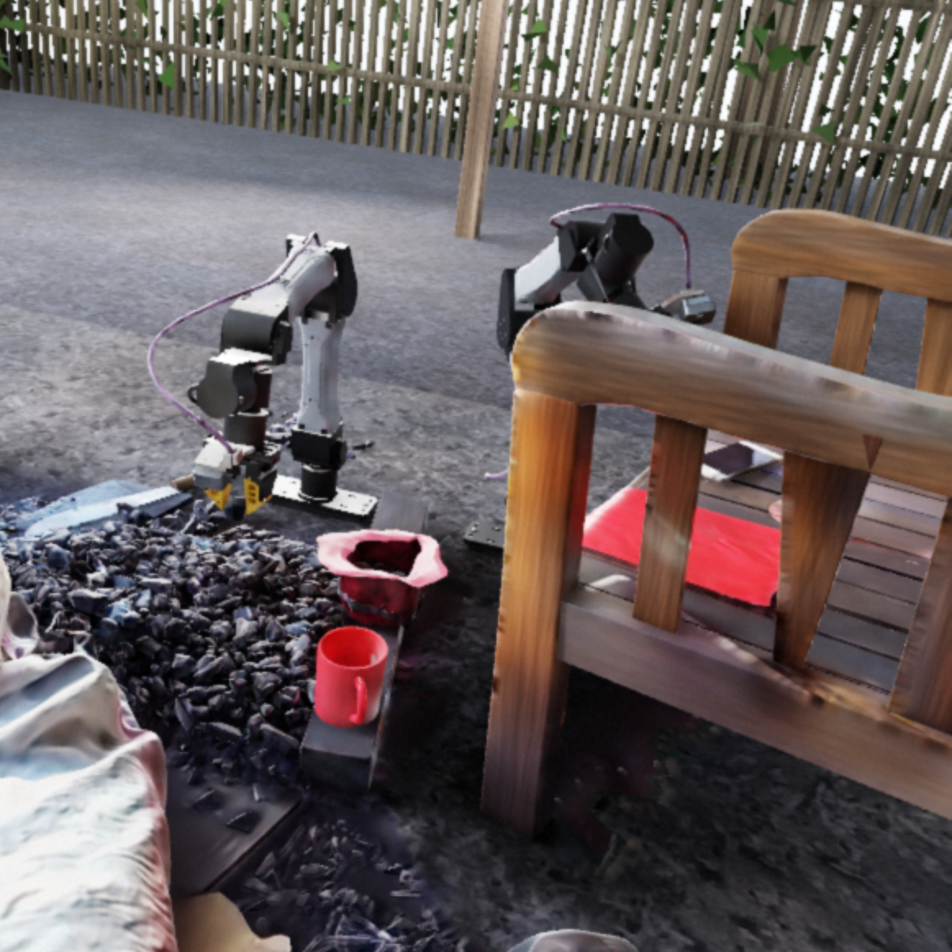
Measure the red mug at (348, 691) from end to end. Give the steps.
Physical size: about 11.5 cm
Endpoints: (345, 727), (354, 627)
Size in pixels = sqrt((354 - 345)^2 + (727 - 627)^2) = 100 px
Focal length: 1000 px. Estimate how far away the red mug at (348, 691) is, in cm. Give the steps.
Depth = focal length * physical size / size in pixels = 1000 * 11.5 / 100 = 115.0 cm
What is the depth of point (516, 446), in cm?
93.8
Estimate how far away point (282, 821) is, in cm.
109.9
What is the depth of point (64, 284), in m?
2.697
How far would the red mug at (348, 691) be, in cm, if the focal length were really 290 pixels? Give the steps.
Depth = focal length * physical size / size in pixels = 290 * 11.5 / 100 = 33.4 cm
